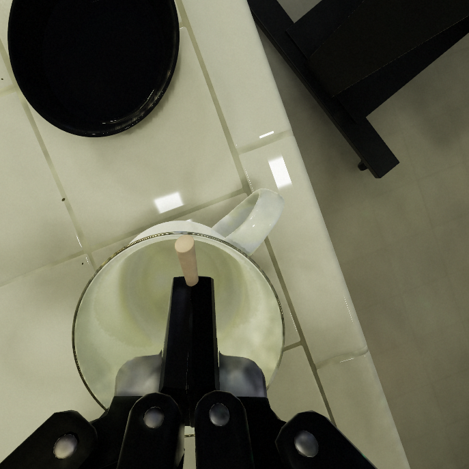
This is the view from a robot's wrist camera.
Operator: Relative to the gripper, how far over to the left or right is the black pan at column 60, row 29 (millimeters)?
Robot: 80 to the left
Operator: How far forward is the black pan, measured from the fingertips along where the gripper points (millimeters)? Number only.
Robot: 167
